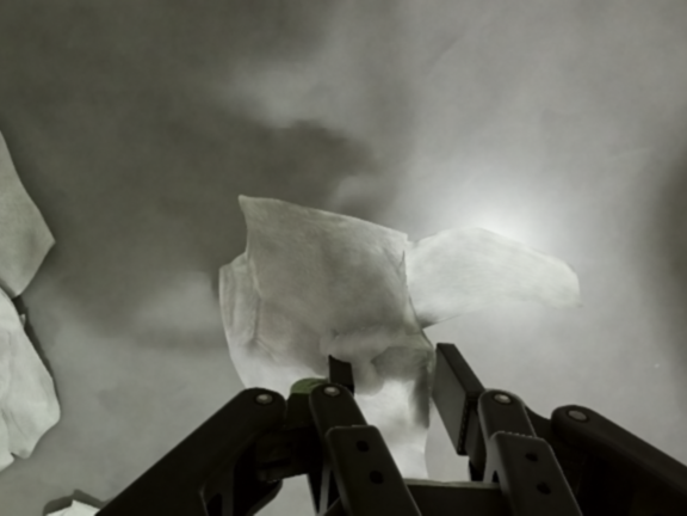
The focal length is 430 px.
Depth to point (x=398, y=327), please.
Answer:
14.6 centimeters
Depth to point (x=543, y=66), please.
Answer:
24.0 centimeters
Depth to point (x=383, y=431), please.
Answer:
17.7 centimeters
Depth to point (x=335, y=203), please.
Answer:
25.9 centimeters
